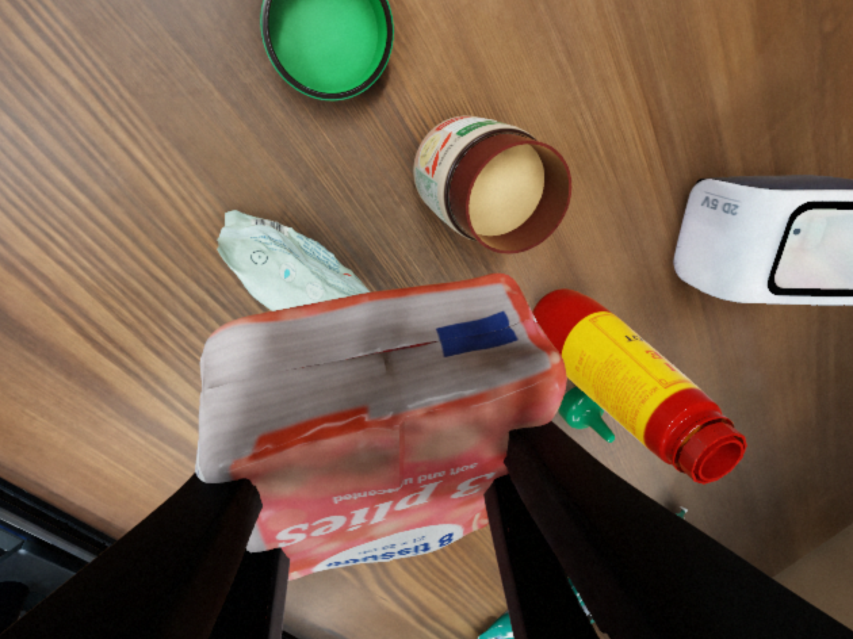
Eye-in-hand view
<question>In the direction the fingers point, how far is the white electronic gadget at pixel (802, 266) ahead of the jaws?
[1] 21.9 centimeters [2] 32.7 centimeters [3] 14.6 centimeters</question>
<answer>[1]</answer>
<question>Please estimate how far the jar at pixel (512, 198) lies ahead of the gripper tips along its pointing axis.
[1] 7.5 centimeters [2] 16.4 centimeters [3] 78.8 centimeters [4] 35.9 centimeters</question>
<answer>[2]</answer>
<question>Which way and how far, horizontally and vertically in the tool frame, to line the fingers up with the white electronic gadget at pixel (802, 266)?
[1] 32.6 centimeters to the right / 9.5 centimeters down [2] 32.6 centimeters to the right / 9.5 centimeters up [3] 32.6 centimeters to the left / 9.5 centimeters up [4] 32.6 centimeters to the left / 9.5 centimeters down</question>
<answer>[1]</answer>
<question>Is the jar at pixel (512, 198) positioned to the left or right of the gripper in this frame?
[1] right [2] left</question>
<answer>[1]</answer>
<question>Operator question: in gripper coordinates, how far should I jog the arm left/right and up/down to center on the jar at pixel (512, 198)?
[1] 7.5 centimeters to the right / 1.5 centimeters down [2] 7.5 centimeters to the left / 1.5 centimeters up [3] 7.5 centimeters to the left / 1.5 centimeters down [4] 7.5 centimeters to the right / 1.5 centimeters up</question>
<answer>[1]</answer>
